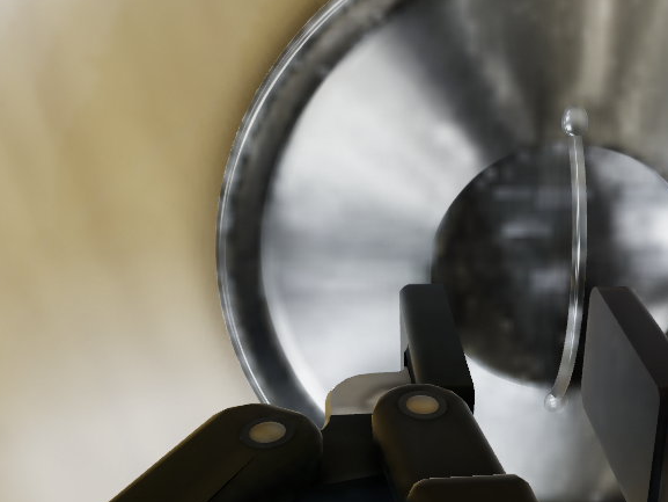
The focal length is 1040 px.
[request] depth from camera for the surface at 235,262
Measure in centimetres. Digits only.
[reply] 18.2
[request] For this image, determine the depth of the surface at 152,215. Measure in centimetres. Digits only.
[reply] 18.5
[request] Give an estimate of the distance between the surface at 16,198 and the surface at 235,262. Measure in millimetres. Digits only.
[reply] 40
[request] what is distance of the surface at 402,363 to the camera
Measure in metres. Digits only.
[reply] 0.164
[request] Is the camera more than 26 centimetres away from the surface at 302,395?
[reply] no
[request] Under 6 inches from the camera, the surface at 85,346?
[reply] no
